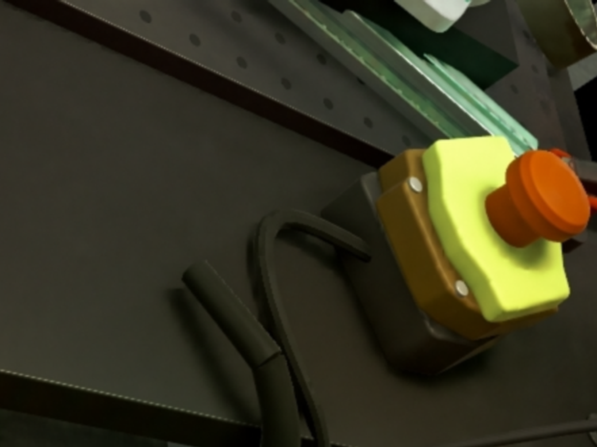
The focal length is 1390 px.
> how wide the stop button seen at (493, 278) is, in cm? Just the number.
10.5
